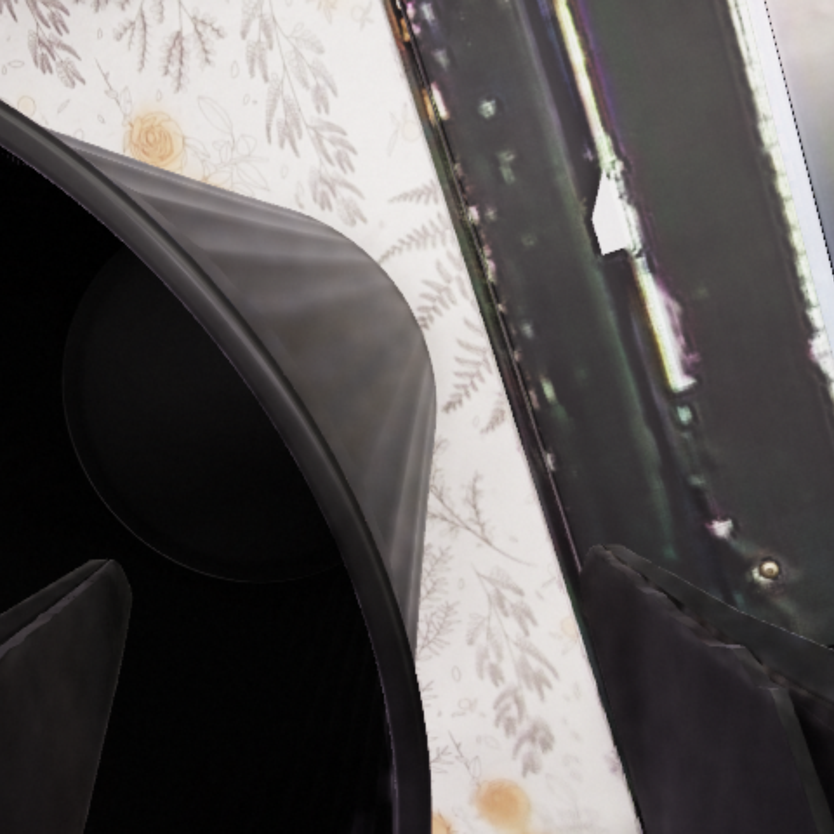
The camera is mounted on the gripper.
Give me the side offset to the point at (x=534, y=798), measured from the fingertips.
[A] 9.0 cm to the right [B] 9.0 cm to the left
A
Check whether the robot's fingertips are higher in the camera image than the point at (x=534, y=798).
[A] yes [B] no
A
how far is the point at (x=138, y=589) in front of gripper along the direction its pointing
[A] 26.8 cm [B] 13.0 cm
B
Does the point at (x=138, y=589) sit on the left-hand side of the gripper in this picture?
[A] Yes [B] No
A
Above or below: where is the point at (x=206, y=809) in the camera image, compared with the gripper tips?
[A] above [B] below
B
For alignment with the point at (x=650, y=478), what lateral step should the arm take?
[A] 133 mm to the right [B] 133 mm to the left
A
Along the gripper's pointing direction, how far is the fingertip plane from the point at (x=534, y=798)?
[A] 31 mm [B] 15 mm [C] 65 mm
C
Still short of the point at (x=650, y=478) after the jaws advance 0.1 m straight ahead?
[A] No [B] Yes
B
